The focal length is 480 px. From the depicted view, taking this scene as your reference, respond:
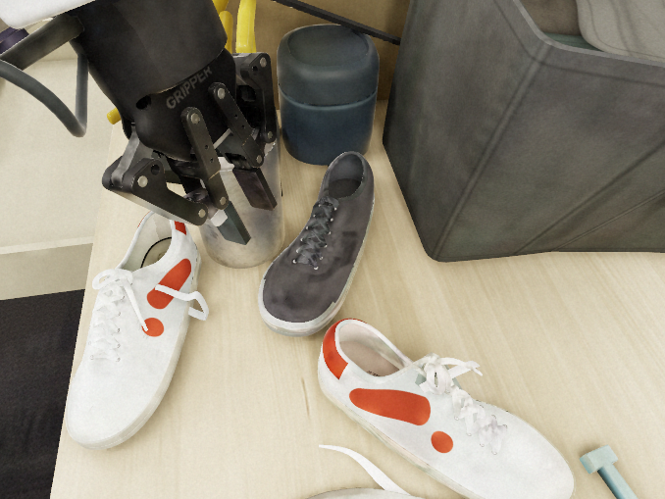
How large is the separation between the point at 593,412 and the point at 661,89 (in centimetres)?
30.4

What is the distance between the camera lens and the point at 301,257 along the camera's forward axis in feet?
1.68

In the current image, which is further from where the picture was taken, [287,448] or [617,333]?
[617,333]

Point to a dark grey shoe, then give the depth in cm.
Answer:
(307,302), 49.2 cm

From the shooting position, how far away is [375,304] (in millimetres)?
535

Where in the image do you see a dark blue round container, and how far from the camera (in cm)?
(325,144), 64.2 cm

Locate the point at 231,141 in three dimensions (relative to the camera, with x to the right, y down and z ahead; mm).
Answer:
(-66, -70, 309)

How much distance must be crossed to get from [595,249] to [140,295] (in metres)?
0.52

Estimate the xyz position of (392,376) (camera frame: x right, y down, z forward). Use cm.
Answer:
(5.2, 11.1, 41.9)

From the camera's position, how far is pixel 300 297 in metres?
0.49

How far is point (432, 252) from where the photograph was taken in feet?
1.85

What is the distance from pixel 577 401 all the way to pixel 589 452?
2.17 inches

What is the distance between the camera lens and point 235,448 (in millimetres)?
436

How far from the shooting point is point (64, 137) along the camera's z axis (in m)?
0.95

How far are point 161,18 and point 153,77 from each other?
2.8cm

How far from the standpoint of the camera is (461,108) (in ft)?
1.41

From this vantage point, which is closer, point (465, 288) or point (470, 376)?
point (470, 376)

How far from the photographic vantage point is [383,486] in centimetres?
41.5

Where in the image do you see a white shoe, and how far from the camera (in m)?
(478,457), 0.395 m

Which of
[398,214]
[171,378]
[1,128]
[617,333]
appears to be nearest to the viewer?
[171,378]
